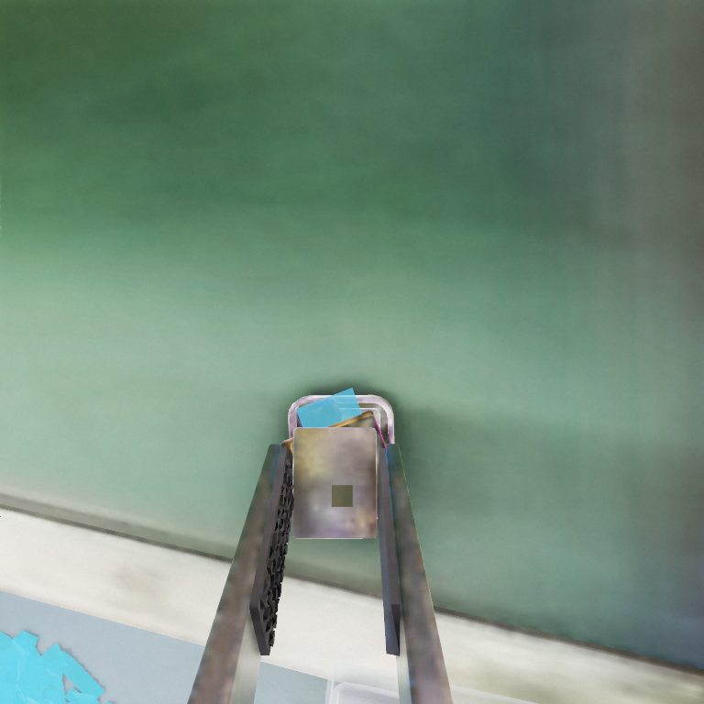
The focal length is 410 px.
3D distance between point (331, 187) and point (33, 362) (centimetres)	15.0
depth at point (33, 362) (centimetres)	17.7
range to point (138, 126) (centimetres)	15.9
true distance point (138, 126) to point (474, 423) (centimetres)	17.3
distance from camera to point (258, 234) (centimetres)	15.6
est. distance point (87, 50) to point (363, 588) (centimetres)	24.0
